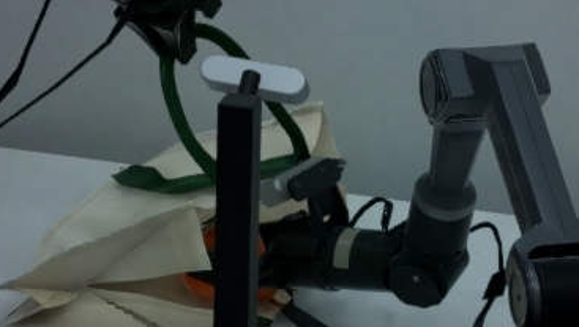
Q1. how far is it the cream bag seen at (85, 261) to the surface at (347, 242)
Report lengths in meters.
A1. 0.24

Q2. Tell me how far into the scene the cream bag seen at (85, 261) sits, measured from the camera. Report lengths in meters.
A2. 4.38

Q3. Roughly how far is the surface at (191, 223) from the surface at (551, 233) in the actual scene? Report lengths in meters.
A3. 0.48

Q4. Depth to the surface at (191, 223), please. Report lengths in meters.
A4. 4.31

